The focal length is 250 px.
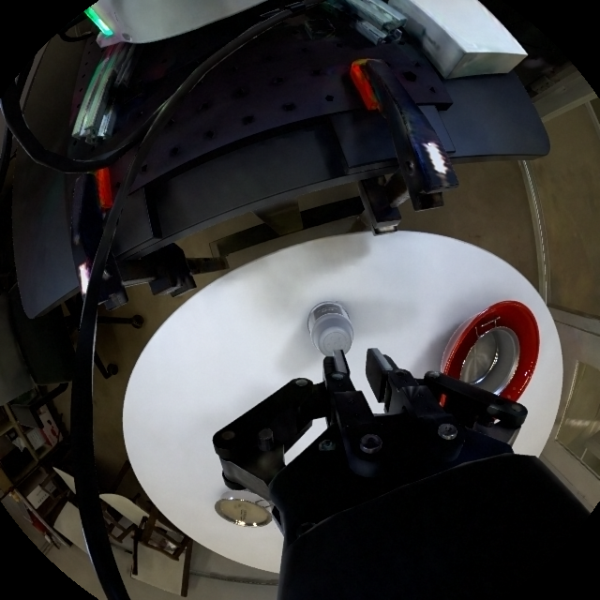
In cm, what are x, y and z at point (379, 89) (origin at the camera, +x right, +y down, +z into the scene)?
(4.5, -12.0, 10.1)

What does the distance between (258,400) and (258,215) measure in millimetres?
355

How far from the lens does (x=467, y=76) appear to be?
0.11 meters

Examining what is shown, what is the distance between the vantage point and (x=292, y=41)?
10.8cm

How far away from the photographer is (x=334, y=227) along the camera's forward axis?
0.96m

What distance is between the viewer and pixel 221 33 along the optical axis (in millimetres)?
106

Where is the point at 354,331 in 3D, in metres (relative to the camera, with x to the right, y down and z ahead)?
(0.061, 0.035, 0.269)

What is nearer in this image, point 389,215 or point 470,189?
point 389,215

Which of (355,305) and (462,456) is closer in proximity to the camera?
(462,456)

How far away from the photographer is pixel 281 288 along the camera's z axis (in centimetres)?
26.4

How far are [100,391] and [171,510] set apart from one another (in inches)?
49.71

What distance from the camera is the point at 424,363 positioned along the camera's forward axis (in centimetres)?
27.4

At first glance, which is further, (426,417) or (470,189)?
(470,189)

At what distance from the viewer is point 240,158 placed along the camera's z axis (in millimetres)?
136

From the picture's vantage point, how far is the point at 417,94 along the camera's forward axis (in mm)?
112

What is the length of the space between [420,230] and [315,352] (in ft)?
2.98

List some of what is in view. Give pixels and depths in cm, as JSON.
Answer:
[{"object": "small silver pan", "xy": [243, 494], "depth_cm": 30.8}, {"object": "chair", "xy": [124, 504], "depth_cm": 87.1}, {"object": "grey container", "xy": [326, 317], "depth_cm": 21.4}]

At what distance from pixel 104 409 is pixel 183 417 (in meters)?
1.52
